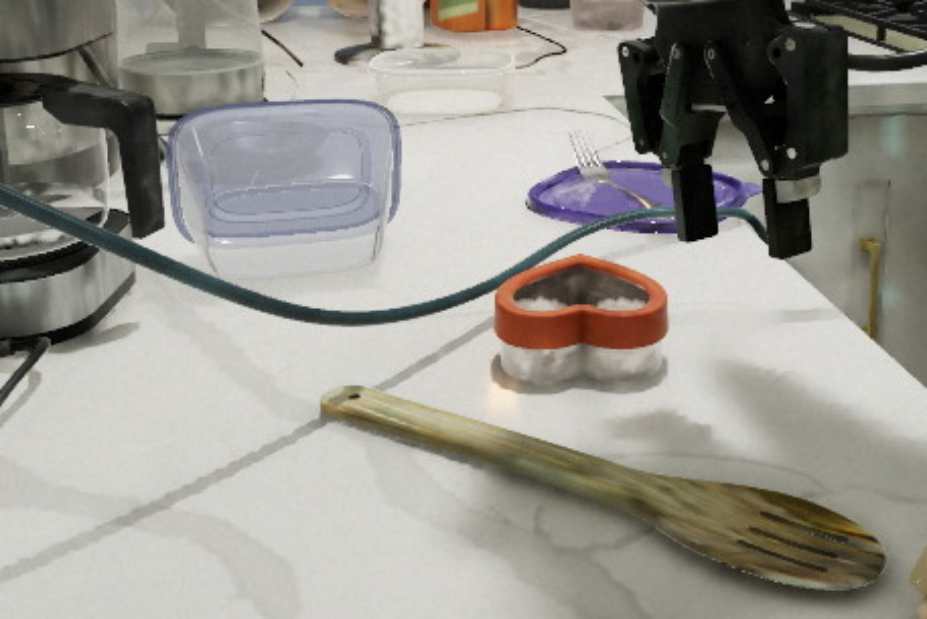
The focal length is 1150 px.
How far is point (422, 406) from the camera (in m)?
0.59
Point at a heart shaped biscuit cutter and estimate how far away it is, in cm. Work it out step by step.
Pixel: (554, 337)
Edge pixels: (493, 317), (668, 317)
Size in the image = 668 - 493 = 175 px
True size: about 9.8 cm
Depth = focal length * true size / size in the image = 1150 * 9.8 / 175 = 64.4 cm
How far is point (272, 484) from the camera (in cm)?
53.3
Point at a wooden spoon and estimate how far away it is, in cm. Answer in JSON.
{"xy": [763, 540], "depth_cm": 48.3}
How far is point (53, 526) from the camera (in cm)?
49.8
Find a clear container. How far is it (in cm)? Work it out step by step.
Pixel: (266, 165)
Edge pixels: (176, 191), (395, 191)
Size in the image = 395 - 176 = 219 px
True size: about 14.8 cm
Depth = focal length * true size / size in the image = 1150 * 14.8 / 219 = 77.7 cm
